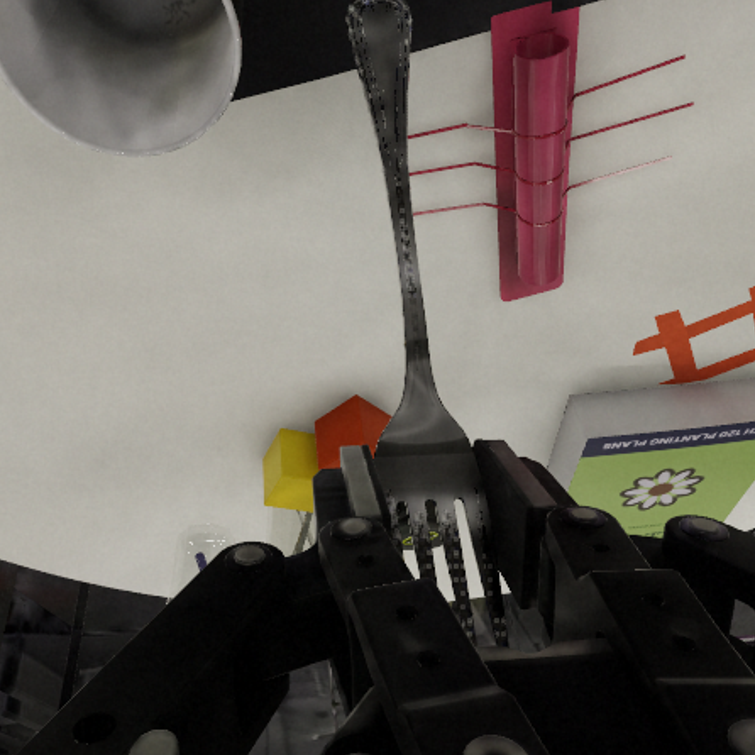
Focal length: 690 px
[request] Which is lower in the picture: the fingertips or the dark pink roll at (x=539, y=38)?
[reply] The fingertips are lower in the picture.
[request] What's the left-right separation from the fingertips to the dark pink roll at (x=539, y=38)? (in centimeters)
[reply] The off-center distance of the dark pink roll from the gripper centerline is 9.9 cm to the right.
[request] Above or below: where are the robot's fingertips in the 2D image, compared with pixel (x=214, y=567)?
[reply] In the 2D image, the robot's fingertips are above pixel (x=214, y=567).
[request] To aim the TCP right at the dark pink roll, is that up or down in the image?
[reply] Per the wrist feed, pointing the jaws at the dark pink roll needs a move up.
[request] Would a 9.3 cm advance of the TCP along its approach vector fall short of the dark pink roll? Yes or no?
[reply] Yes
